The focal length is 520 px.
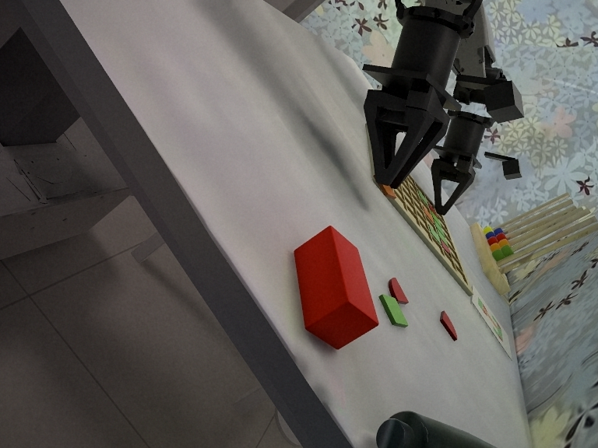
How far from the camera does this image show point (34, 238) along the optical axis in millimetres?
1020

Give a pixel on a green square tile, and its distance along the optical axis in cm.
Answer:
(394, 317), 38.3 cm

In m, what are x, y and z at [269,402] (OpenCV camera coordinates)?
(-0.083, 0.503, 1.475)

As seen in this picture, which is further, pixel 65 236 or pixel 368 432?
pixel 65 236

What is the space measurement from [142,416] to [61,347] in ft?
0.71

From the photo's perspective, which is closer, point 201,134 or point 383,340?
point 201,134

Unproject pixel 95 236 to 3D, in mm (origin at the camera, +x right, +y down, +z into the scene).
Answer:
(-497, 31, 1319)

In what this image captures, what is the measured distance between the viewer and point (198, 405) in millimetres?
1257

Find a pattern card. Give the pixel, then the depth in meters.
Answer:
(483, 306), 0.713 meters

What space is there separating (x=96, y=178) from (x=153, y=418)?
0.52 metres

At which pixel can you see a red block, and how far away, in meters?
[340,288], 0.271 meters

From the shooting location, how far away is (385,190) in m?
0.50

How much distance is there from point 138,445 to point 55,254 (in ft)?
1.47

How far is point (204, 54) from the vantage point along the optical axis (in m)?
0.40

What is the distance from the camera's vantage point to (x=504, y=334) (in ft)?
2.37

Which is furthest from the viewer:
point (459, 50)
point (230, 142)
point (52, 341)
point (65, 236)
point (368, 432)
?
point (65, 236)

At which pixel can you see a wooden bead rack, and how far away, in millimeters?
(480, 240), 1050 millimeters

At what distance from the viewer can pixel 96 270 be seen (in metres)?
1.26

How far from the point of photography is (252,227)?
0.968 ft

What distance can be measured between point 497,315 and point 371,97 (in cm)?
46.0

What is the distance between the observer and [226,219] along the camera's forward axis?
0.28 metres
